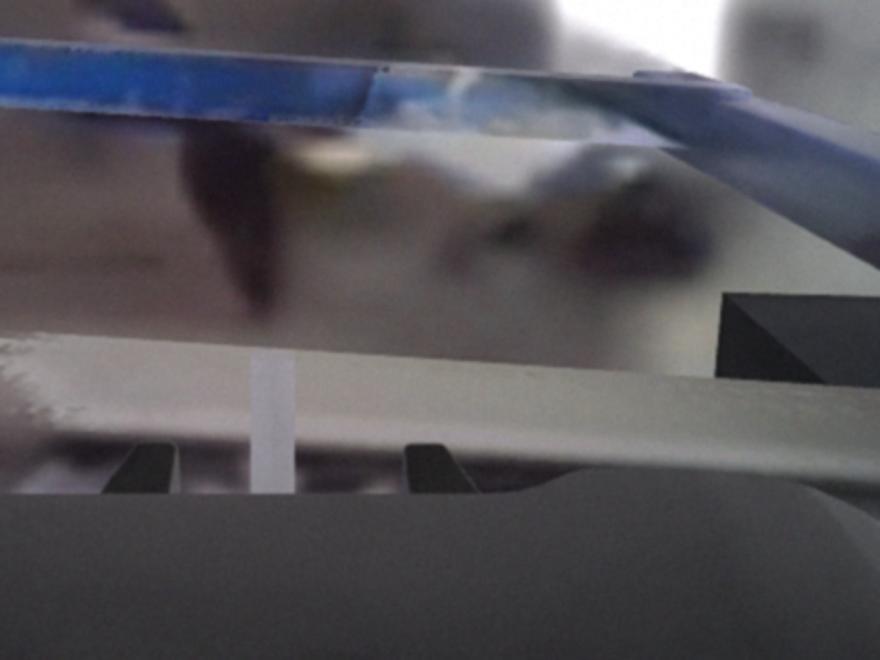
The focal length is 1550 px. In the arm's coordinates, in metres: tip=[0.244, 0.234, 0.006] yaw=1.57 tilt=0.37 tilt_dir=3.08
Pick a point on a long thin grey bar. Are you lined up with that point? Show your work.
Long thin grey bar: pixel (281, 472)
Where the gripper would land: (289, 430)
Gap right in the image: about -0.001 m
Gap up in the image: about -0.005 m
Image right, in the arm's axes = (cos(yaw), sin(yaw)) = (cos(1.57), sin(1.57)) = (0.001, 1.000)
Image up, in the arm's axes = (-sin(yaw), cos(yaw)) = (-1.000, 0.001)
Move = gap right * image right + gap up * image up = -0.001 * (0.001, 1.000) + (-0.005) * (-1.000, 0.001) = (0.005, -0.001) m
Target = tip + move = (0.244, 0.234) + (0.005, -0.001) = (0.249, 0.233) m
Length of the move = sqrt(0.005^2 + (-0.001)^2) = 0.005 m
Lined up (within 0.02 m)? 0.005 < 0.02, so yes
